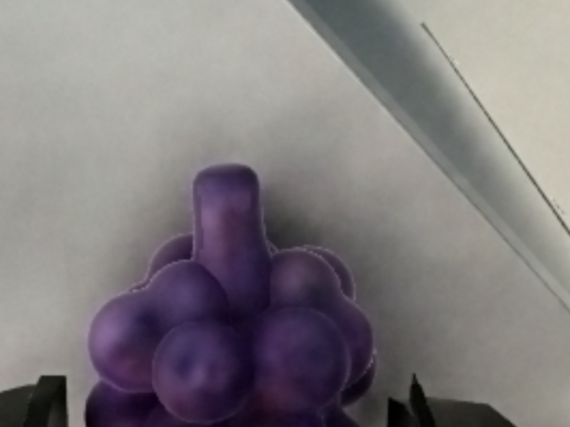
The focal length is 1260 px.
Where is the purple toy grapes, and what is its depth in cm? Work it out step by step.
Location: (211, 340)
Edge pixels: (90, 323), (366, 316)
Size in pixels = √((366 - 90)² + (323 - 316)²) = 276 px
Physical size ≈ 3.9 cm
Depth = focal length × physical size / size in pixels = 1260 × 3.9 / 276 = 17.8 cm
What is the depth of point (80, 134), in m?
0.201
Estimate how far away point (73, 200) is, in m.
0.204
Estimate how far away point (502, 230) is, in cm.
21.1
